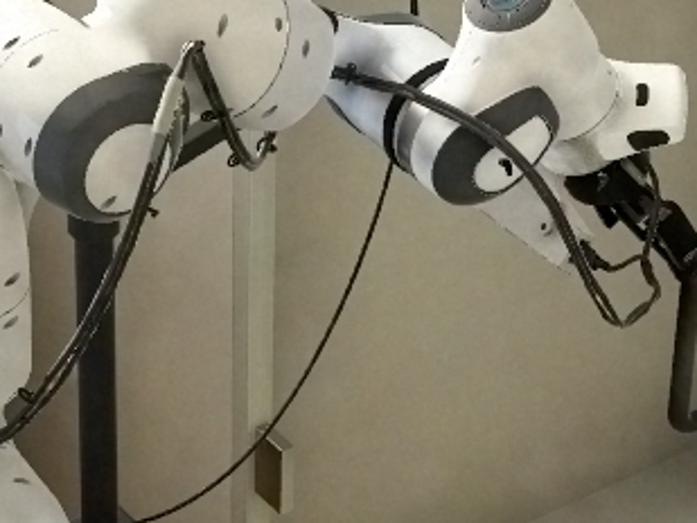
[request] From the camera's point of view, is the spot at pixel 154,296 more than 2 m away? Reply YES or NO.
[reply] YES.
[request] From the camera's point of view, is the spot at pixel 195,77 more than 3.7 m away? Reply YES or NO.
[reply] NO.
[request] From the camera's point of view, is the spot at pixel 267,89 more than 2 m away? Reply YES or NO.
[reply] YES.
[request] From the camera's point of view, is the spot at pixel 93,116 more than 1 m away? Reply YES or NO.
[reply] YES.
[request] From the camera's point of view, is the spot at pixel 517,1 more than 1.9 m away? Reply YES or NO.
[reply] YES.
